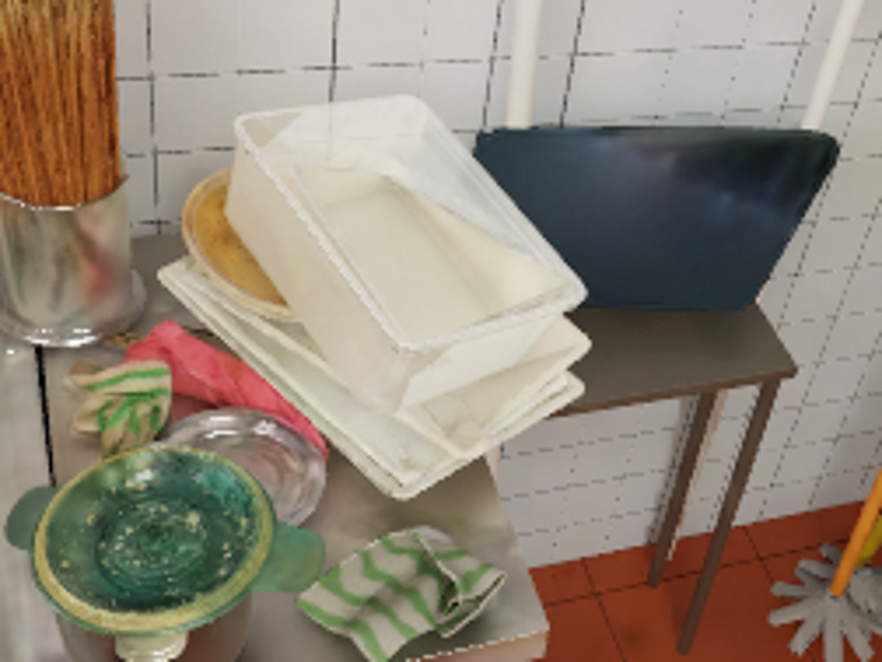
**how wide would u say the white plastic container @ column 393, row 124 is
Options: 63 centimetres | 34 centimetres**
34 centimetres

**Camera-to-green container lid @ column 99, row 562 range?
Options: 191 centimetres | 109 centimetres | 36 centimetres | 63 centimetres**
109 centimetres

